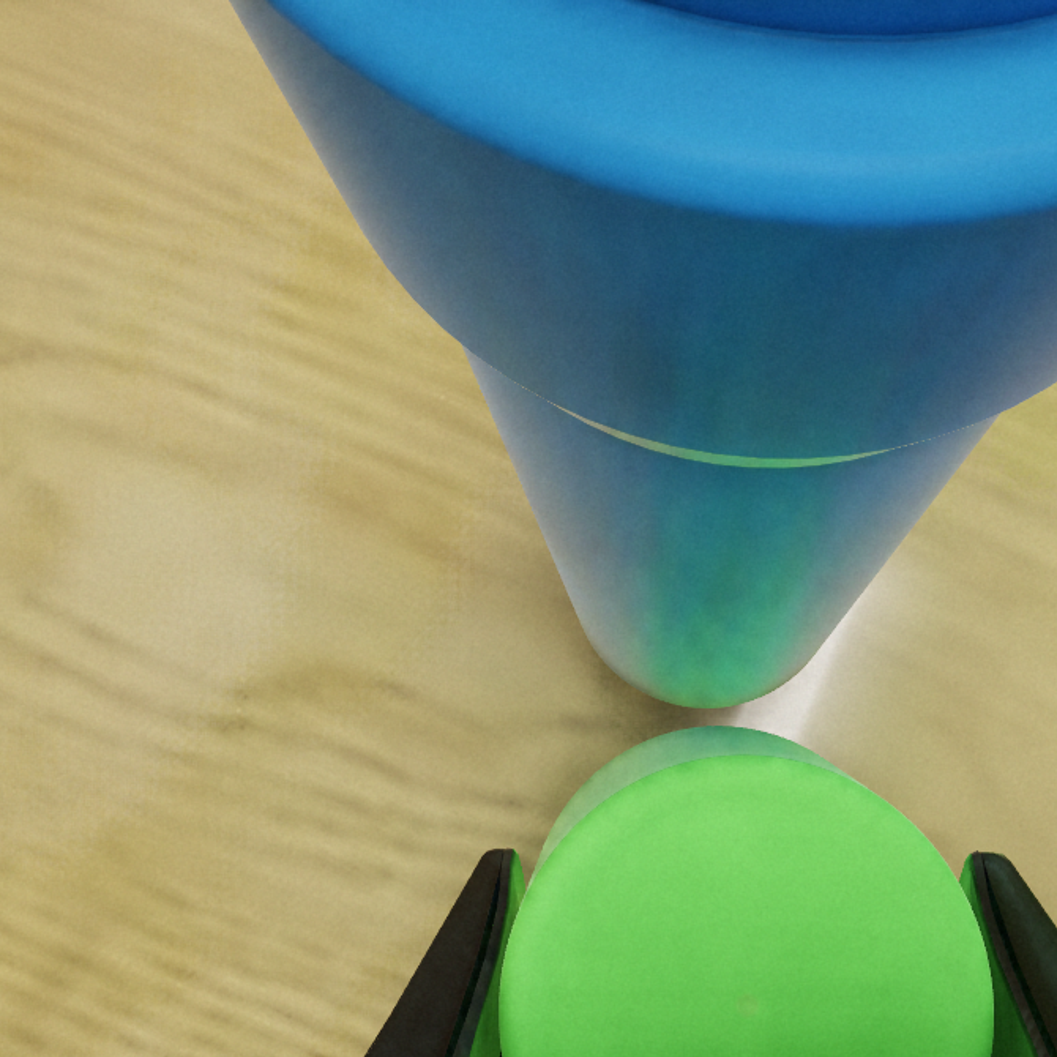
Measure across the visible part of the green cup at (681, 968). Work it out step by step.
Real size ≈ 4.2 cm
Edge pixels: (501, 968), (989, 968)
Size in pixels = 989 - 501 = 488 px
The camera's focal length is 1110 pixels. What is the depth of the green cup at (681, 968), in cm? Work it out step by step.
Depth = focal length * real size / size in pixels = 1110 * 4.2 / 488 = 9.6 cm
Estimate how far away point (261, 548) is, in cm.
18.8
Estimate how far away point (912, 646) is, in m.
0.187
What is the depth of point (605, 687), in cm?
18.5
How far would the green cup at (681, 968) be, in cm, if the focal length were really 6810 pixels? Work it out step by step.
Depth = focal length * real size / size in pixels = 6810 * 4.2 / 488 = 58.6 cm
